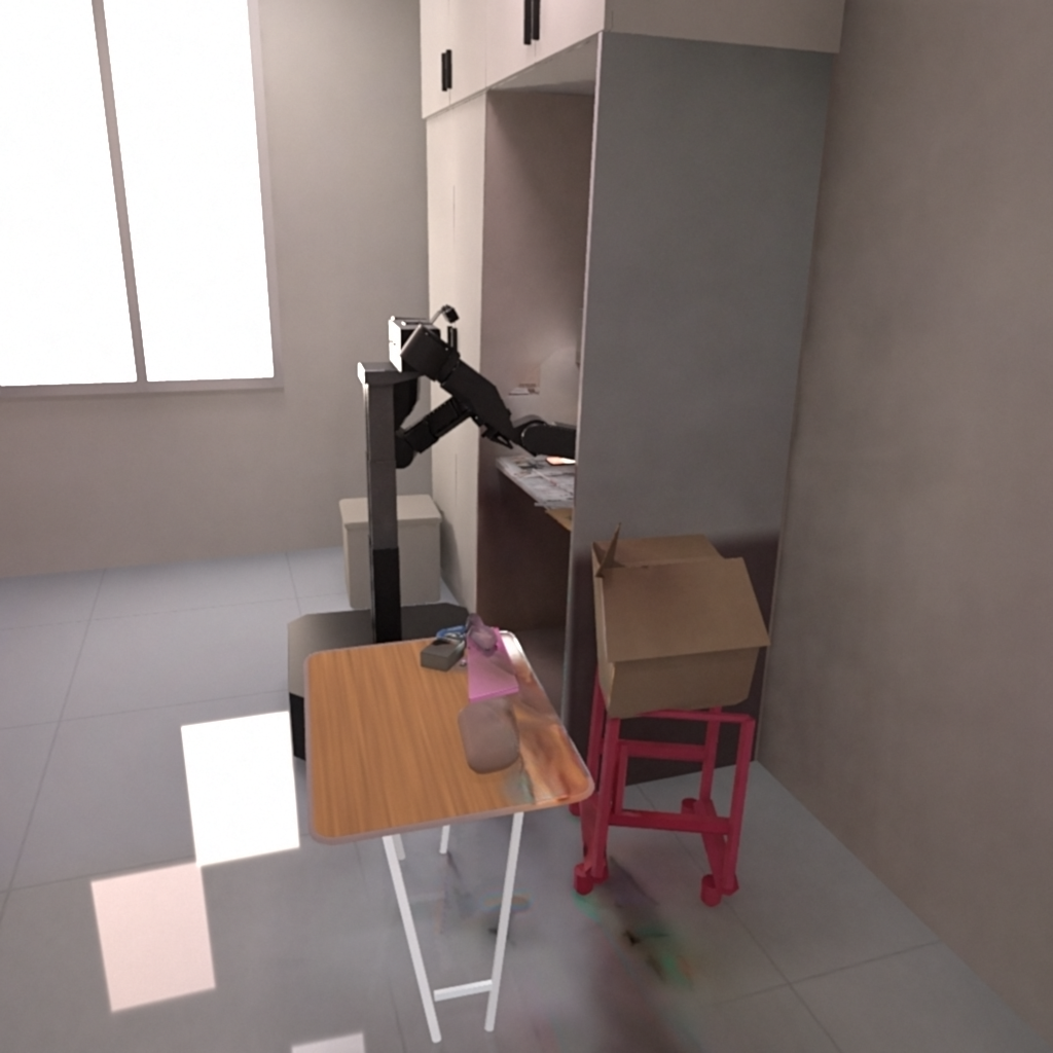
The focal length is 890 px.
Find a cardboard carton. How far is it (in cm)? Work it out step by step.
Location: (683, 609)
Edges: (596, 621), (760, 613)
Span in the image = √((760 − 596)² + (621 − 613)²) = 164 px
Actual span ≈ 36.7 cm
Distance from the camera = focal length × actual span / span in the image = 890 × 36.7 / 164 = 199.2 cm
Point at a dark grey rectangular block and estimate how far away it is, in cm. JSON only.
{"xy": [442, 657], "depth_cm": 203.7}
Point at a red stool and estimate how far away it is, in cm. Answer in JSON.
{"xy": [697, 822], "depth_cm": 203.9}
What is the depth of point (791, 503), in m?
2.40
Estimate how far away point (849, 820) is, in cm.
227.8
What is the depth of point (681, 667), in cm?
196.0
